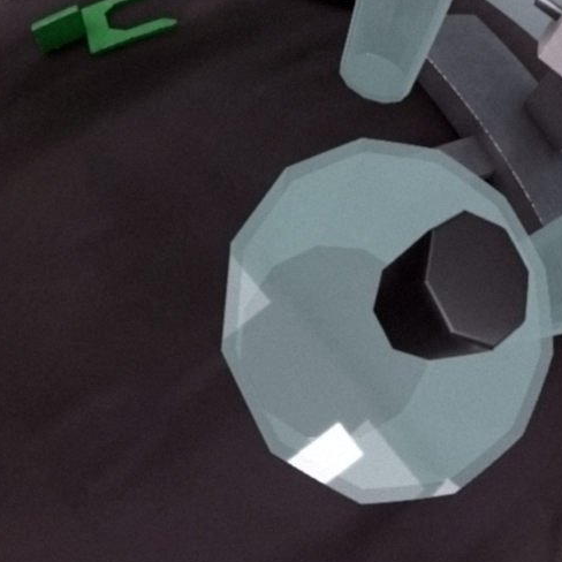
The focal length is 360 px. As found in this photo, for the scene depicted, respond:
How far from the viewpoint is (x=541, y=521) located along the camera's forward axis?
14.2 centimetres

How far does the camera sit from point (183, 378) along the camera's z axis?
0.15m

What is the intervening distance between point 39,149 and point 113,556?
0.734 feet

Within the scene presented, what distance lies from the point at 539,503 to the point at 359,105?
0.25 metres

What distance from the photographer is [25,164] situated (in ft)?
0.55

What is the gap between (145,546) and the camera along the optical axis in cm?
12.5

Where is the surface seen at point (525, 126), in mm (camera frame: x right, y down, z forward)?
(157, -92, 179)

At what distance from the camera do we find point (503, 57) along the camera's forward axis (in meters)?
0.20

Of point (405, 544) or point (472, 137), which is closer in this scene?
point (405, 544)

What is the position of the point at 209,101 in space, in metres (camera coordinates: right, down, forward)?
(-0.038, -0.102, 0.186)

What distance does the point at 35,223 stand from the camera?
0.519 feet

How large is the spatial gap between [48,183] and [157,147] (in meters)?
0.06

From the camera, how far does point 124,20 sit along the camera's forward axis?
20.4 cm

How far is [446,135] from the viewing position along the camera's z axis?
0.642ft

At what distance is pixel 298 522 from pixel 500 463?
10.6 cm

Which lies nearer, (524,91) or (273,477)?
(273,477)

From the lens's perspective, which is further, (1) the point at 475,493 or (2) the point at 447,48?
(2) the point at 447,48

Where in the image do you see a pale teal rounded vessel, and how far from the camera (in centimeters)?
[401,385], 7.8 centimeters
